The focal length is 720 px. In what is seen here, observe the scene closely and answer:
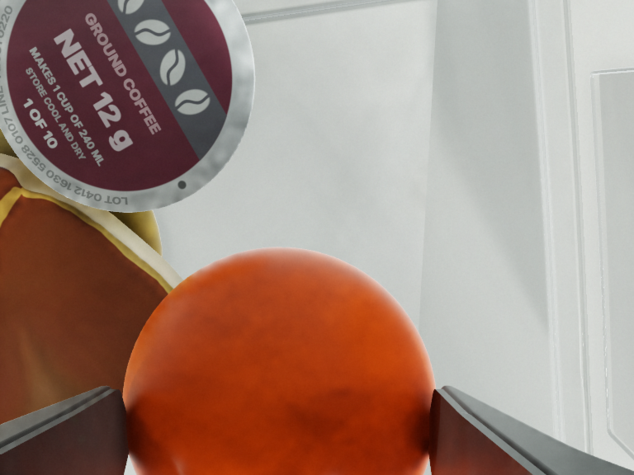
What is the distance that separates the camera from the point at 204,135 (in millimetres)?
133

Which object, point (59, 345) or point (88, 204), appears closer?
point (88, 204)

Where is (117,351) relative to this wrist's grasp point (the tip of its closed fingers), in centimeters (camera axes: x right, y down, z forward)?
(-4.0, 0.1, 6.1)

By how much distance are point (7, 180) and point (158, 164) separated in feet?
0.133

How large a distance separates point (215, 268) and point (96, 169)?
0.041 meters

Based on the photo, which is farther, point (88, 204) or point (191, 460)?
point (88, 204)

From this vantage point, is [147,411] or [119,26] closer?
[147,411]

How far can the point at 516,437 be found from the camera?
6.9 centimetres

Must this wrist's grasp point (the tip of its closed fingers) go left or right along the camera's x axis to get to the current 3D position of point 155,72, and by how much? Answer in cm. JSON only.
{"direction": "left", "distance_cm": 2.3}

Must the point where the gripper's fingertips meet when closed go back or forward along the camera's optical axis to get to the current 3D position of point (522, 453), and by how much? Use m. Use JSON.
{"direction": "back", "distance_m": 0.040}

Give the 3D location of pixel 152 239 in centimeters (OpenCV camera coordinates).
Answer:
(-4.0, 0.1, 17.7)

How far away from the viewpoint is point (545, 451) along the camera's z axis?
6.4cm

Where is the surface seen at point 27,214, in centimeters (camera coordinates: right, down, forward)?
(-6.2, -0.5, 15.5)

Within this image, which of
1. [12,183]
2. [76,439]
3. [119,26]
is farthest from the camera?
[12,183]

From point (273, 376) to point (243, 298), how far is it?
0.012 meters

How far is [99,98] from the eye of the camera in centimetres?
13.2

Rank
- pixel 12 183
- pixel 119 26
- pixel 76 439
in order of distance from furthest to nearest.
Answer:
pixel 12 183
pixel 119 26
pixel 76 439

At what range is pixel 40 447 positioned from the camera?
7.3 cm

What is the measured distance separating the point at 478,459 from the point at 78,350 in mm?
115

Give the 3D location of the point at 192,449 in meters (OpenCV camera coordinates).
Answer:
(-0.016, 0.028, 0.094)

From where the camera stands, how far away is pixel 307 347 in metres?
0.095

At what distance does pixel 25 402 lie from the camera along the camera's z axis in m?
0.168

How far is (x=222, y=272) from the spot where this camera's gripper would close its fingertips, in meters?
0.021

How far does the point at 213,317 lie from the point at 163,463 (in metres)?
0.021

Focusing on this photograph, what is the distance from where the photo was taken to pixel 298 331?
0.315ft

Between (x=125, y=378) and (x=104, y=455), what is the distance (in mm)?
16

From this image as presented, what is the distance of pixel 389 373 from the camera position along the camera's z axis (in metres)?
0.099
